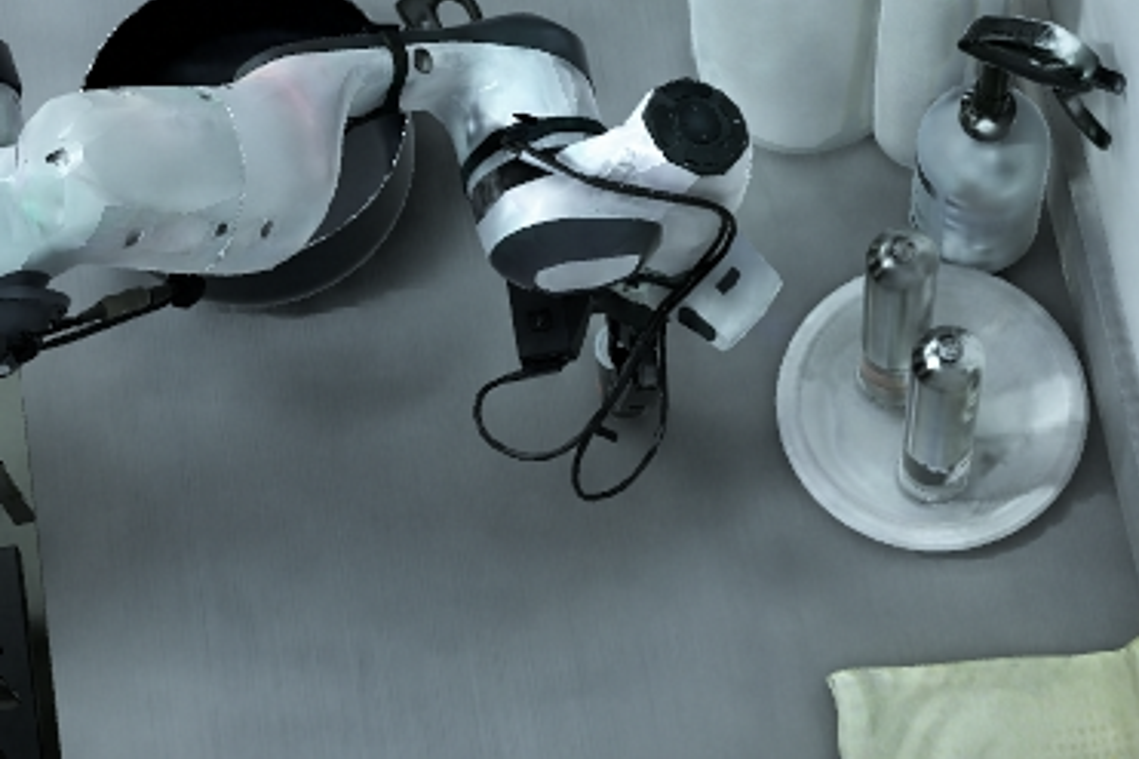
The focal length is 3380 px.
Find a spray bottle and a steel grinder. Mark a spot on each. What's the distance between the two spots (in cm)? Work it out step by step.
Spray bottle: at (987, 213), depth: about 244.3 cm
Steel grinder: at (870, 382), depth: about 246.4 cm
Difference in the image plane: about 14.8 cm
Depth difference = 246.4 - 244.3 = 2.1 cm
Total distance = sqrt(difference in the image plane^2 + depth difference^2) = sqrt(14.8^2 + 2.1^2) = 14.9 cm
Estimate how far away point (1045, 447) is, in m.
2.47
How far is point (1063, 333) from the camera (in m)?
2.50
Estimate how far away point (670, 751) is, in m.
2.38
